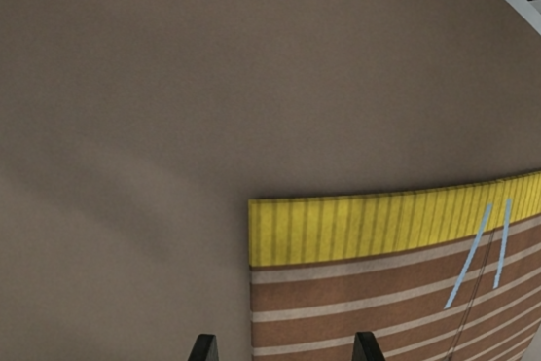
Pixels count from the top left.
Prompt: Give the up/down error between the gripper's forward axis and the spot at (42, 87), measured in the wrist camera view.
Response: 10.3 cm up

Prompt: What movement along the gripper's own three axes takes its tips to the spot at (36, 272)?
Response: 13.4 cm left, then 0.7 cm up, then 2.0 cm forward

Prompt: Is the spot at (42, 87) to your left, gripper-wise? Reply YES or NO.
Response: YES

Prompt: Determine whether the spot at (131, 287) is positioned to the right of the gripper in the frame. Reply YES or NO.
Response: NO

Prompt: Along the direction of approach, how far does the spot at (42, 87) lie ahead of the tips?
Response: approx. 0.9 cm

